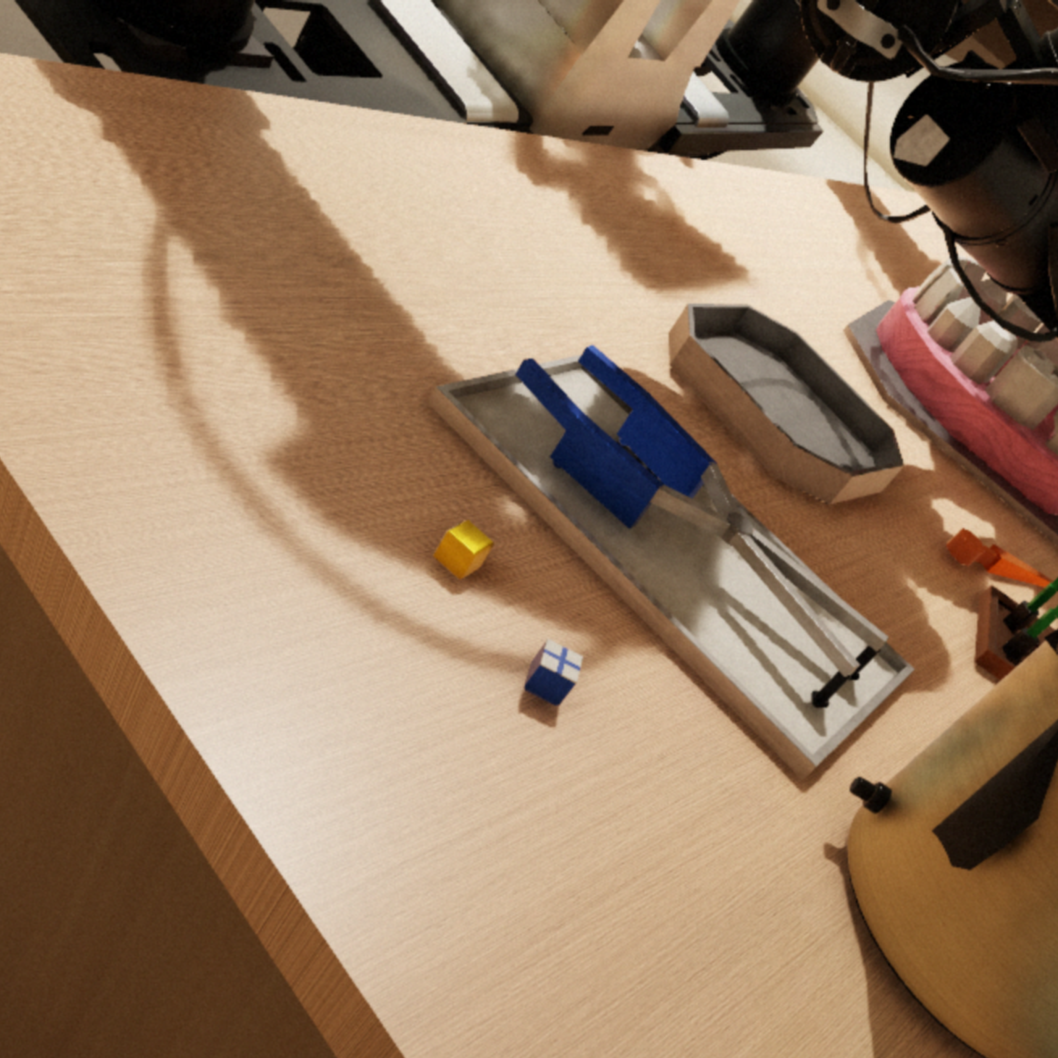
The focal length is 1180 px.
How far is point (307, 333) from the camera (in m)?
0.45
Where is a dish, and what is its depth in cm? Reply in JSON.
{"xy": [756, 390], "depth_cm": 62.0}
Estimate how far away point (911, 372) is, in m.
0.73
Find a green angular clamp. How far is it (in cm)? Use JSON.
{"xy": [1018, 616], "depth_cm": 57.2}
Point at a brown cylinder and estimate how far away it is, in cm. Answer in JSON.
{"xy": [1057, 944], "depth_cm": 33.9}
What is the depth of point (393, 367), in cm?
46.7
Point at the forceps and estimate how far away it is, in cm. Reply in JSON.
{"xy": [627, 475], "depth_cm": 45.2}
